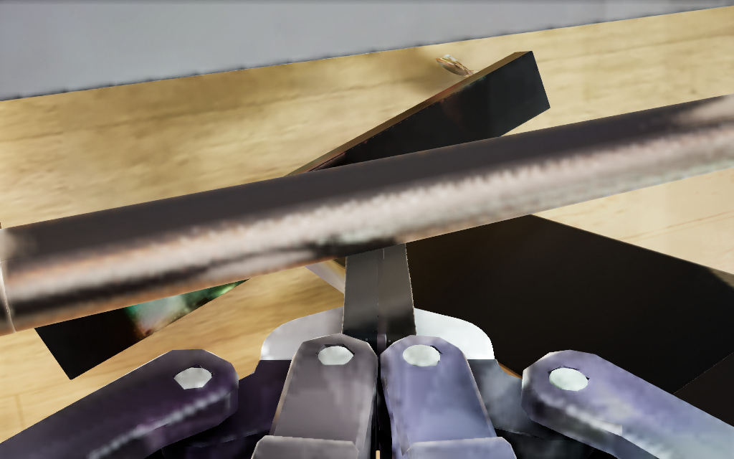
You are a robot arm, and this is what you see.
[request] Pick the nearer of the surface at (360, 396) and the surface at (279, 119). Reply in plain English.
[reply] The nearer one is the surface at (360, 396).
[request] distance camera the surface at (498, 458)
In inches, please. Reply in plain English.
[reply] It's 3.7 inches away.
[request] How far does the surface at (380, 0) lie from the point of view of this shot (inches)? Reply in plain English.
[reply] Close to 3.9 inches.
[request] Is the surface at (375, 100) less than 20 inches away from where the picture was taken?
[reply] No.
[request] In this photo, does the surface at (93, 295) lie less than 7 inches from the point the shot was taken from?
[reply] Yes.
[request] How much distance lies between the surface at (498, 458) and the surface at (360, 396), point to point (inches)? Reply in plain English.
[reply] Roughly 0.9 inches in a straight line.
[request] distance from camera to the surface at (48, 206) (inches)? Reply in plain English.
[reply] I'd estimate 36.1 inches.
[request] Between the surface at (375, 100) and the surface at (48, 206), how far is it (inches)? Reply in plain English.
[reply] Approximately 15.8 inches.
